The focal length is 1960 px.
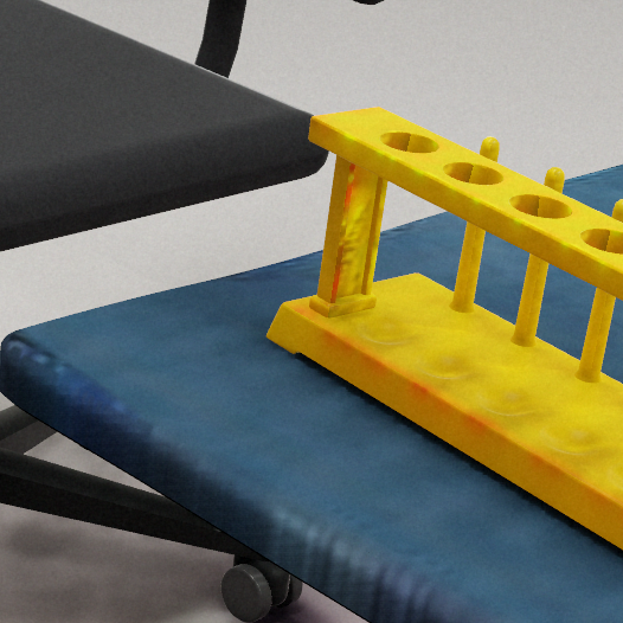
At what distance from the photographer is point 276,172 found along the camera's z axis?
1.701 metres

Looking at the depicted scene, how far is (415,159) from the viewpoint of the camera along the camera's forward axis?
0.671m

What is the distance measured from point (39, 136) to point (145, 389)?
938 mm

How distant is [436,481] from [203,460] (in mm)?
77

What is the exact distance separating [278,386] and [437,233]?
183mm

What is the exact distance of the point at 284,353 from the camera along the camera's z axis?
0.724 meters

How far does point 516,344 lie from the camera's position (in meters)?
0.718

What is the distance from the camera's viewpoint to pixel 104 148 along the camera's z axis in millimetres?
1587

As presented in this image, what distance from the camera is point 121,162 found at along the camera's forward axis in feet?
5.165

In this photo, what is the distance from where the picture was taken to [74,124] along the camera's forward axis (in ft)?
5.345

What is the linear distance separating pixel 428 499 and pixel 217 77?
3.949 feet

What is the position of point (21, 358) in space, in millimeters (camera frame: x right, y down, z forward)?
(-102, 17, 700)

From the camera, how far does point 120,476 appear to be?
210.3cm

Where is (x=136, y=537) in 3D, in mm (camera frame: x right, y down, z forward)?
(-178, 229, 1992)

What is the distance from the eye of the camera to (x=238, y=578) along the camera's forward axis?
6.106ft

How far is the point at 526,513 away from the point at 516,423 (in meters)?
0.037

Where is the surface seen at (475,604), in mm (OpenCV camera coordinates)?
(49, 87, 579)
